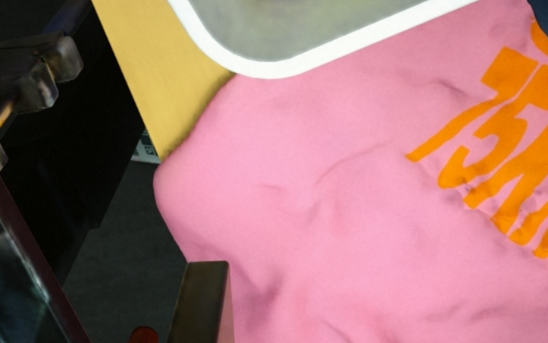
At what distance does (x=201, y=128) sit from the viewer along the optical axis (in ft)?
1.574

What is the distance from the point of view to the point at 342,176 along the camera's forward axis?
495 millimetres

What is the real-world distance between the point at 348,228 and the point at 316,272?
1.24 inches

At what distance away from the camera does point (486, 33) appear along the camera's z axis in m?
0.438

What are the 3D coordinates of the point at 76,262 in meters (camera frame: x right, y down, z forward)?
(-0.329, 0.152, 1.553)

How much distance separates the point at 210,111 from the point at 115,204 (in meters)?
1.029

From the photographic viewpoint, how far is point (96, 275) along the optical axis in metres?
1.562

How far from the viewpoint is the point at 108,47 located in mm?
765

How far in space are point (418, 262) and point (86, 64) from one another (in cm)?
34.8

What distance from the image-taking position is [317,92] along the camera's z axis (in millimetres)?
464

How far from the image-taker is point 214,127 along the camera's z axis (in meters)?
0.475

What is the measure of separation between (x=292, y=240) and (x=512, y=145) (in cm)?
12.7

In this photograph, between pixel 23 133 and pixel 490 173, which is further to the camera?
pixel 23 133

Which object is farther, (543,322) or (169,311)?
(169,311)

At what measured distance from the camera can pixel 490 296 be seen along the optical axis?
0.522m

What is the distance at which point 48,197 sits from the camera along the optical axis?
63.0 cm

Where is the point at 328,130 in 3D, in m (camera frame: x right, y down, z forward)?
(0.028, -0.021, 0.473)

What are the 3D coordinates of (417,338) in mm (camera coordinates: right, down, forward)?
(83, 97, 539)

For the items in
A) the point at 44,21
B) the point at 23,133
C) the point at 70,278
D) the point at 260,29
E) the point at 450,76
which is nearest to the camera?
the point at 260,29

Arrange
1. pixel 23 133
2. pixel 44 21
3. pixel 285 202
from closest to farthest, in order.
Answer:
pixel 285 202 < pixel 23 133 < pixel 44 21

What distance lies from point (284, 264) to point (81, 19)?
2.892 ft

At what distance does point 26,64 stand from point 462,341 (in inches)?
11.19

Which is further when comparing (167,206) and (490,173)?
(167,206)
